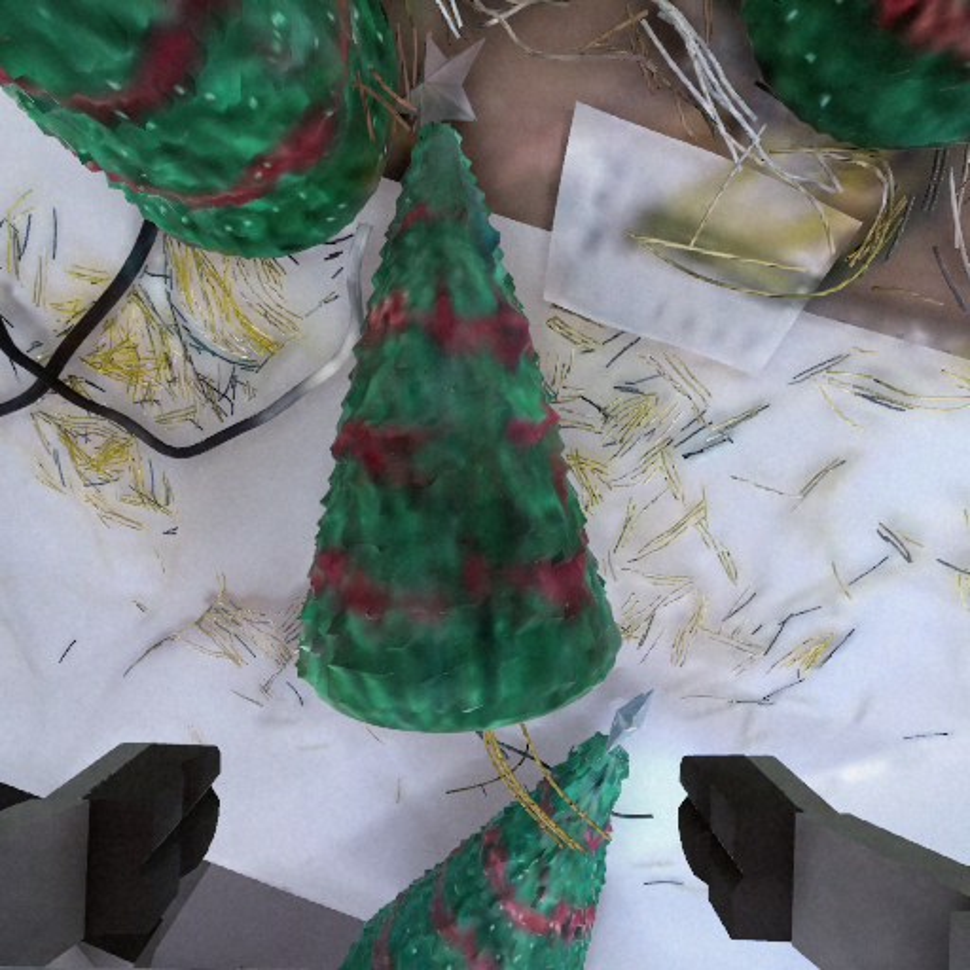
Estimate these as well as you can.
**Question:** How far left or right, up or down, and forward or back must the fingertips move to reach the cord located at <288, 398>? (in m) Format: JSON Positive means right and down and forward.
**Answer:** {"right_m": -0.068, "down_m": -0.087, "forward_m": 0.107}

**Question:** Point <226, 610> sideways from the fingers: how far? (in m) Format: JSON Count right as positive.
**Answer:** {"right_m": -0.115}

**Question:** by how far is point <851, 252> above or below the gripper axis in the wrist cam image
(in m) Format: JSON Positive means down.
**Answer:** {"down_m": -0.126}

